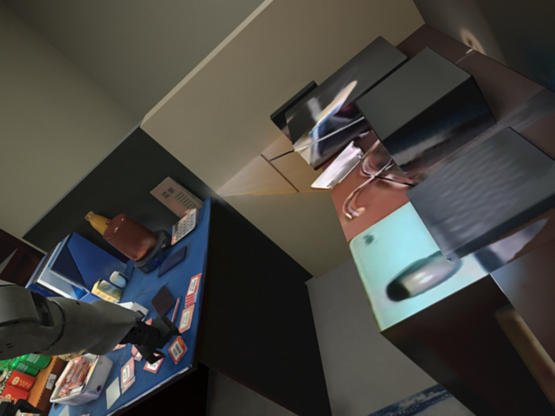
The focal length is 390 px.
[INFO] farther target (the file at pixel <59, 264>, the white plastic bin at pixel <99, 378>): The file.
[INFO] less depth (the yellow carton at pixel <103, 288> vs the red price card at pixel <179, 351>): The red price card.
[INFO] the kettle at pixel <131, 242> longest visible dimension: 0.22 m.
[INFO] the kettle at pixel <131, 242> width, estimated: 0.14 m.
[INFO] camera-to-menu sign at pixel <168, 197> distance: 1.71 m.
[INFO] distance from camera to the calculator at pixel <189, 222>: 1.68 m.
